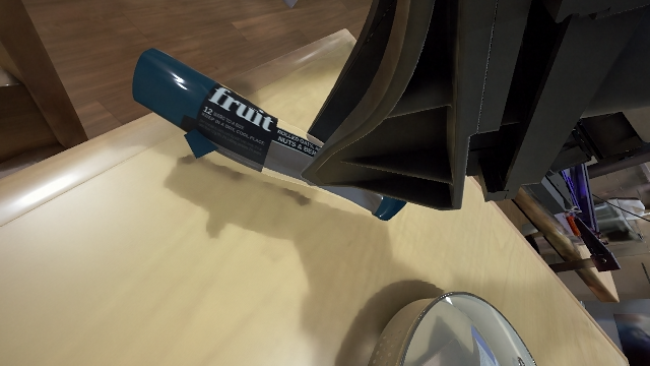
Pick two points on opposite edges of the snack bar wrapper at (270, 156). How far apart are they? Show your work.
True size ≈ 15.3 cm
Edges: (133, 77), (382, 220)
Size in pixels = √((382 − 133)² + (220 − 77)²) = 287 px
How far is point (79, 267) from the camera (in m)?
0.121
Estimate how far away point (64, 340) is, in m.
0.110
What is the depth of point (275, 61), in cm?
25.7
